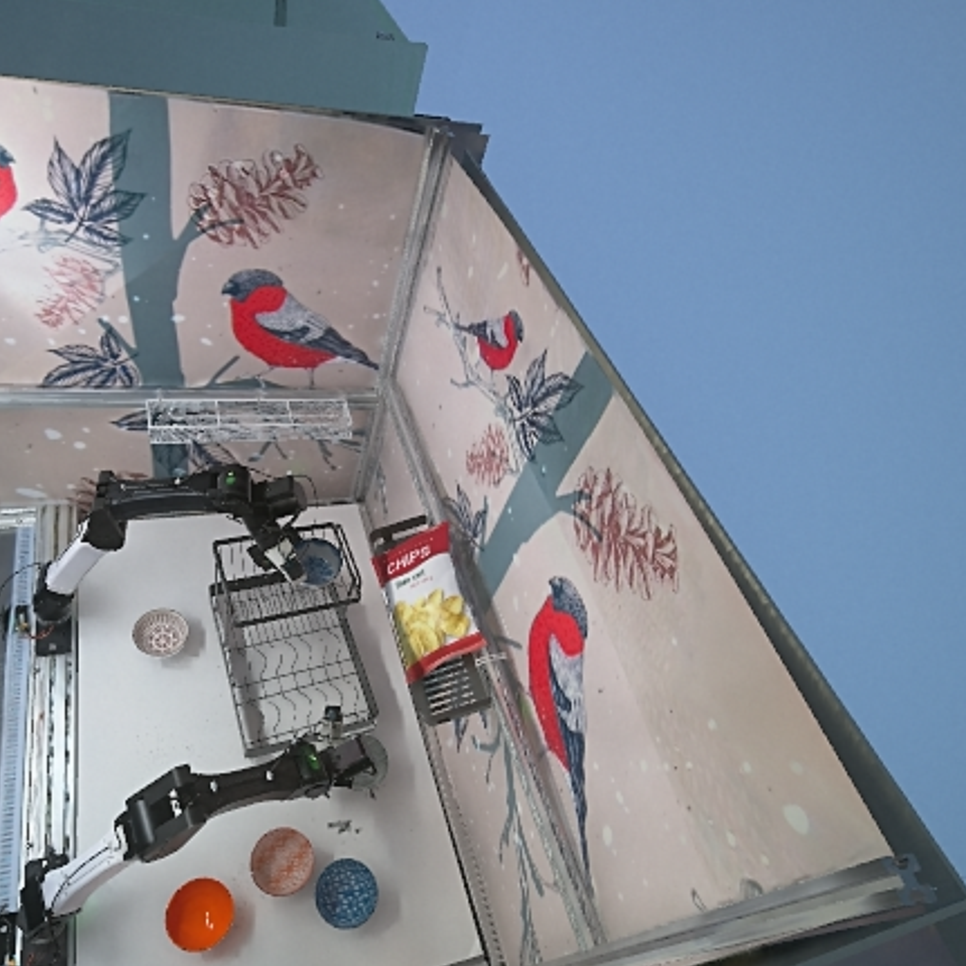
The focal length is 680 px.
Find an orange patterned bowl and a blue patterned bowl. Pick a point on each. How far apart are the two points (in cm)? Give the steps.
Orange patterned bowl: pixel (276, 861), depth: about 128.5 cm
Blue patterned bowl: pixel (337, 888), depth: about 127.8 cm
Difference in the image plane: about 12.5 cm
Depth difference = 128.5 - 127.8 = 0.7 cm
Distance = sqrt(difference in the image plane^2 + depth difference^2) = sqrt(12.5^2 + 0.7^2) = 12.5 cm
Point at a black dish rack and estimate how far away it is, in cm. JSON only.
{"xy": [229, 608], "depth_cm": 129.6}
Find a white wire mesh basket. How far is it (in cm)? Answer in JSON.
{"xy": [279, 415], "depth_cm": 157.1}
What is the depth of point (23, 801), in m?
1.265
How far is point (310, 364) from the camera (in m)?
1.532
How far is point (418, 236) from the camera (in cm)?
129.6
